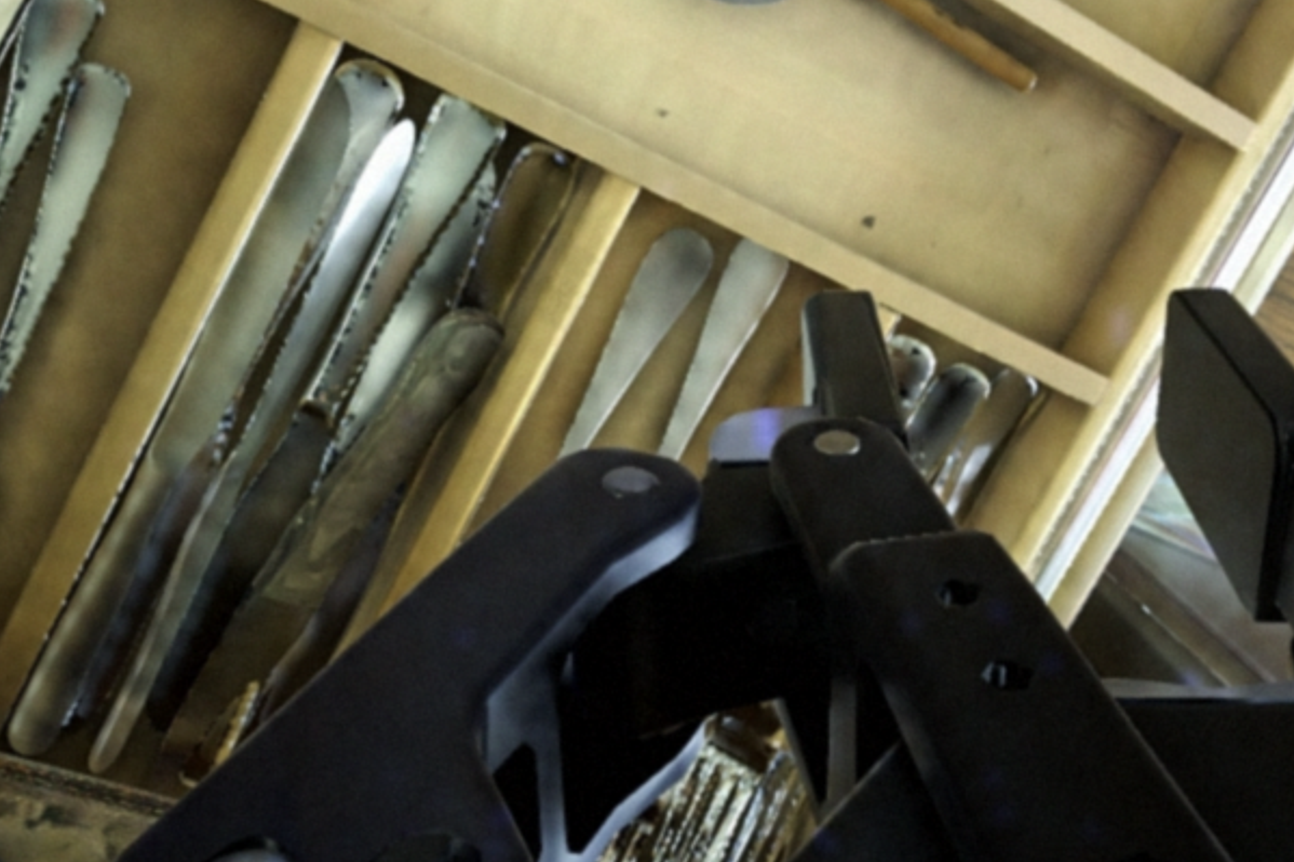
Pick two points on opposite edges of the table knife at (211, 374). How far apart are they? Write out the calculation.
Physical size ≈ 22.3 cm
Edge pixels: (26, 753), (347, 98)
Size in the image = √((347 - 26)² + (753 - 98)²) = 729 px
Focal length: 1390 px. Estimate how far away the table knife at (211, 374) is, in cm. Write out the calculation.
Depth = focal length × physical size / size in the image = 1390 × 22.3 / 729 = 42.5 cm
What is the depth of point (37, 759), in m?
0.432
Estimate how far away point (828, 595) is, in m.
0.104
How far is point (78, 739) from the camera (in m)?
0.434
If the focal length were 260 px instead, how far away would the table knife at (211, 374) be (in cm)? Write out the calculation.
Depth = focal length × physical size / size in the image = 260 × 22.3 / 729 = 8.0 cm
